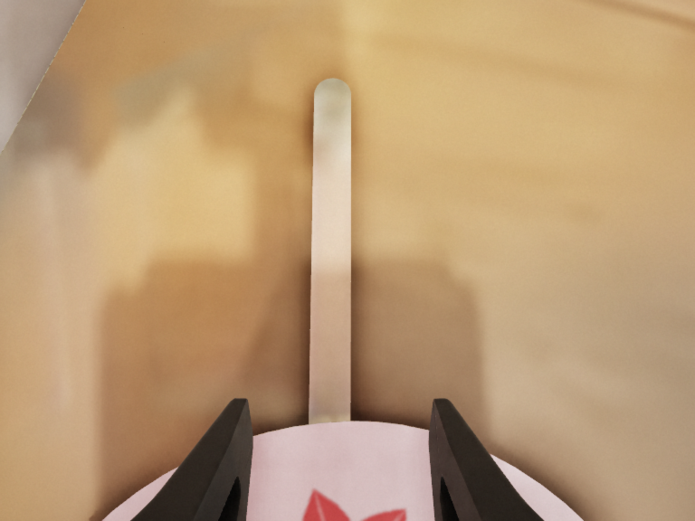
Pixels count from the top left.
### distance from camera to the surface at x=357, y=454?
In this image, the depth of the surface at x=357, y=454 is roughly 0.142 m.

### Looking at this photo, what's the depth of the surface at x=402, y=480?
The distance from the camera to the surface at x=402, y=480 is 0.140 m.

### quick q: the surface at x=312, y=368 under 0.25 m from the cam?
yes

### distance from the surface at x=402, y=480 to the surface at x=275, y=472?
A straight line from the surface at x=402, y=480 to the surface at x=275, y=472 would be 0.033 m long.

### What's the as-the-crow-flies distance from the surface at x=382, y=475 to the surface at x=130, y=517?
Measured point to point, the surface at x=382, y=475 and the surface at x=130, y=517 are 0.064 m apart.

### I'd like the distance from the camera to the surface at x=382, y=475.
The surface at x=382, y=475 appears at a camera distance of 0.141 m.

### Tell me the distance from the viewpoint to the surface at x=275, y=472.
The distance from the camera to the surface at x=275, y=472 comes out to 0.140 m.

